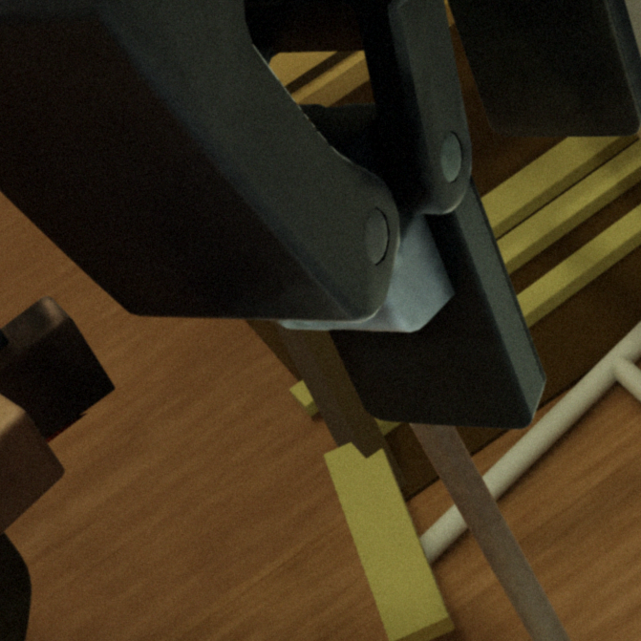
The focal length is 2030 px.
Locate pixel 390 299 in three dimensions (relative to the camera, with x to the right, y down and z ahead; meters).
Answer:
(0.007, -0.002, 0.210)

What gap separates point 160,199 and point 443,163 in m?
0.040

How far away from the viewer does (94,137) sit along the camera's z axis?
16.9 centimetres

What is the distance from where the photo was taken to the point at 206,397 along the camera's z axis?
5.736ft

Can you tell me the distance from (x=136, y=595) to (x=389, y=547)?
0.238 m

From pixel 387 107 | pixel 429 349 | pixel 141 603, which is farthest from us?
pixel 141 603

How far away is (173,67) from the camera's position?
15.9 centimetres

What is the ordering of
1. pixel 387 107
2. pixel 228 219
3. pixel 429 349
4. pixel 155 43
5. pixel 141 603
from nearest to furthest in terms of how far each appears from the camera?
1. pixel 155 43
2. pixel 228 219
3. pixel 387 107
4. pixel 429 349
5. pixel 141 603

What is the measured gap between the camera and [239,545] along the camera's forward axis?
1.603 meters

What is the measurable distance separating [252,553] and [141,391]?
25.3 centimetres

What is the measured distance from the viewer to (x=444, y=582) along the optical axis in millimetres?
1493

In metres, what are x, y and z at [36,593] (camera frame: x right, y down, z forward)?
(-0.228, 0.220, 1.654)

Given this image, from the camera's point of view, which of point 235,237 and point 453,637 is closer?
point 235,237

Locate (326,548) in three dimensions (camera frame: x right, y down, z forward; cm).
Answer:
(0.4, 17.4, 156.4)

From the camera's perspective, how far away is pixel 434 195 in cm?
20.5

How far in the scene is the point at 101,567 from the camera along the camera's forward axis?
64.81 inches

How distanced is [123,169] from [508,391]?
7.6 cm

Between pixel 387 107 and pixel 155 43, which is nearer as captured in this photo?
pixel 155 43

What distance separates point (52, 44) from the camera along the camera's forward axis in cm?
15.6

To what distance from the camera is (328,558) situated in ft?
5.105

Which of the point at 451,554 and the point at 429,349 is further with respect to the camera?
the point at 451,554

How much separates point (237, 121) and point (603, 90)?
10.7cm

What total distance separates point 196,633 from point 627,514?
0.339 meters
